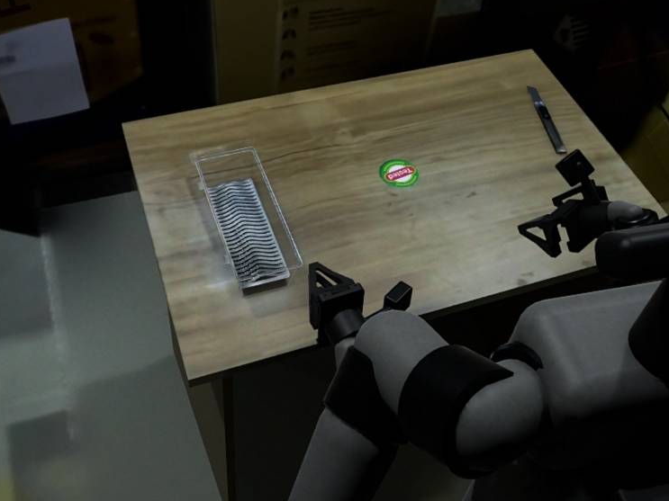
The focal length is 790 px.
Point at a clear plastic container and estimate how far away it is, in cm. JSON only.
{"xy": [257, 240], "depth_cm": 129.8}
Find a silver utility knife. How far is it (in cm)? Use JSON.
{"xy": [559, 146], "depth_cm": 156.7}
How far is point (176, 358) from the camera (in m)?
2.090
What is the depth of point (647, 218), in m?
1.080
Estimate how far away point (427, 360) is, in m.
0.669
